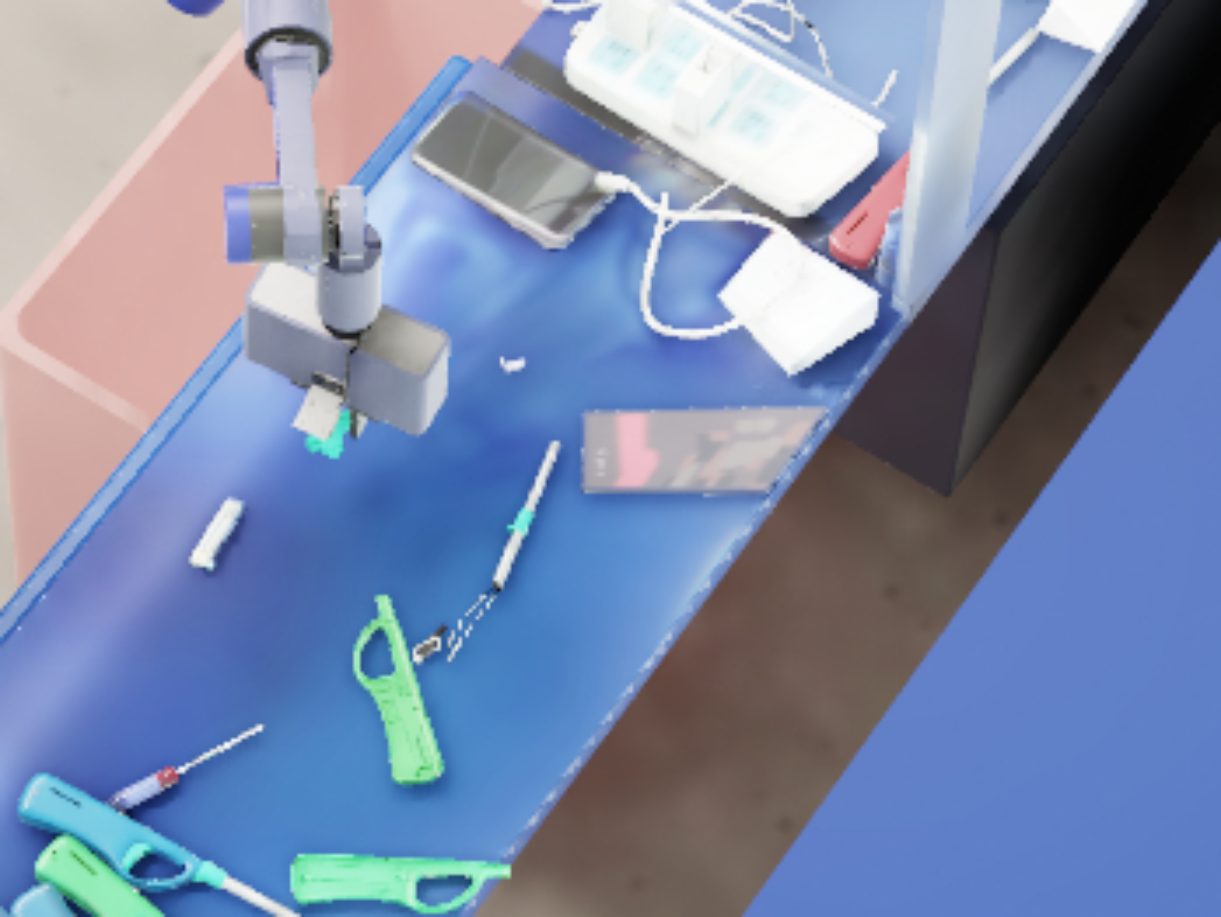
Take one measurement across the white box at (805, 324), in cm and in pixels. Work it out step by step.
Actual size ≈ 9.0 cm
Endpoints: (776, 362), (845, 273)
Size in pixels = √((845 − 776)² + (362 − 273)²) = 113 px
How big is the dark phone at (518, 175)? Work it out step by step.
Actual size ≈ 15.0 cm
Endpoints: (433, 121), (589, 220)
Size in pixels = √((589 − 433)² + (220 − 121)²) = 185 px
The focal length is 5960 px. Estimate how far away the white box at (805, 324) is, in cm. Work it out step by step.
Distance from the camera = focal length × actual size / size in pixels = 5960 × 9.0 / 113 = 474.7 cm
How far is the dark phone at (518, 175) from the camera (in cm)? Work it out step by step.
Distance from the camera = focal length × actual size / size in pixels = 5960 × 15.0 / 185 = 483.2 cm
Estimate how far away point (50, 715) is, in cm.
438.9
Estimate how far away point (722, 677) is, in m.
5.307
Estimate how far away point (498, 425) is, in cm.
455.2
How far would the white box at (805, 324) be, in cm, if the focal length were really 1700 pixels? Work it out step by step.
Distance from the camera = focal length × actual size / size in pixels = 1700 × 9.0 / 113 = 135.4 cm
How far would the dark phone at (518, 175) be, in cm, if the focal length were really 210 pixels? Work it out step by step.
Distance from the camera = focal length × actual size / size in pixels = 210 × 15.0 / 185 = 17.0 cm
